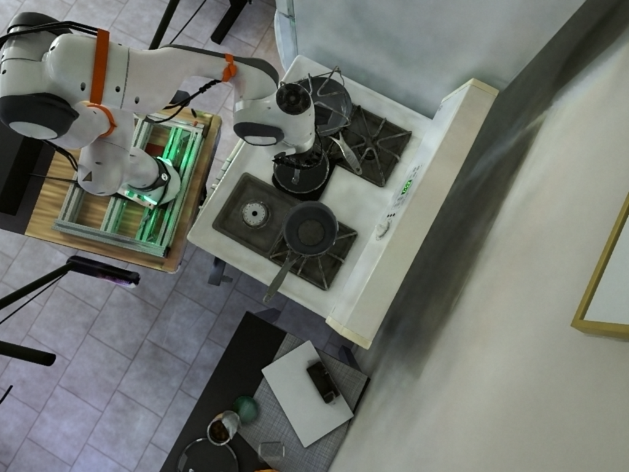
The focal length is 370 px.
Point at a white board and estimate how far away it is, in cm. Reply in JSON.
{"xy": [308, 377], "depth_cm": 128.6}
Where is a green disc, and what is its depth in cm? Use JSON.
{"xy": [245, 413], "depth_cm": 127.4}
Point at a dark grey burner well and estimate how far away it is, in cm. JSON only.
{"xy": [228, 214], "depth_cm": 124.2}
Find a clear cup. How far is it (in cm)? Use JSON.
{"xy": [266, 454], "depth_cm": 125.3}
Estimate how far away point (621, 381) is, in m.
0.369
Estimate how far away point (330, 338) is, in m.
2.032
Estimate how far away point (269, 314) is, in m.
1.661
